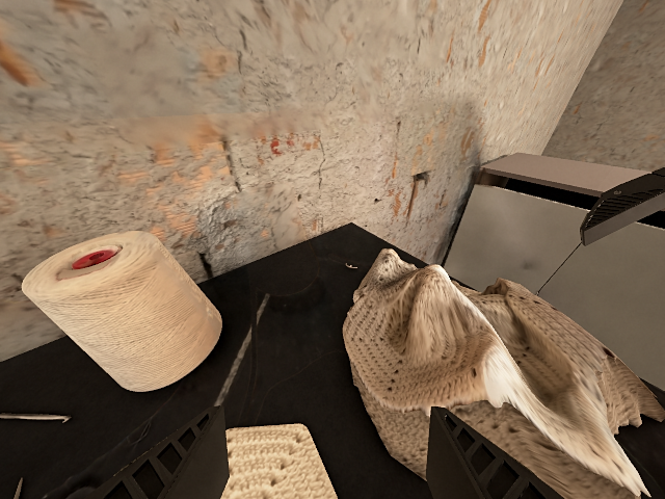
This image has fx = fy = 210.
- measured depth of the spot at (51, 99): 22.5 centimetres.
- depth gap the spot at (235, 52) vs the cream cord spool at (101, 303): 12.0 centimetres.
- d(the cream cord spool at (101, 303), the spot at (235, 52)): 35.7 centimetres.
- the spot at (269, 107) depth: 35.5 centimetres.
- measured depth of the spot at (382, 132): 53.7 centimetres.
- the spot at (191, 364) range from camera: 25.5 centimetres.
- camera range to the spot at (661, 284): 64.6 centimetres.
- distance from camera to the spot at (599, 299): 76.8 centimetres.
